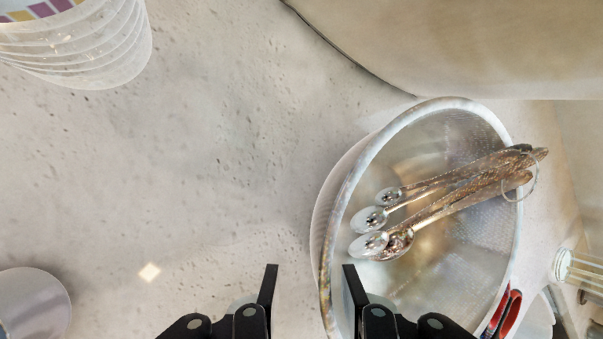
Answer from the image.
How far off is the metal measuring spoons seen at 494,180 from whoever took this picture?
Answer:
It's roughly 0.198 m from the lens.
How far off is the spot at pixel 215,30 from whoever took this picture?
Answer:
It's roughly 0.161 m from the lens.
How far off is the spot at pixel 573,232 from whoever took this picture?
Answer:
It's roughly 0.481 m from the lens.
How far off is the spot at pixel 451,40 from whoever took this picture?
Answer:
It's roughly 0.131 m from the lens.
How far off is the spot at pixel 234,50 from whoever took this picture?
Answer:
It's roughly 0.167 m from the lens.
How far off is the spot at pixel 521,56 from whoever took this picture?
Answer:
It's roughly 0.122 m from the lens.
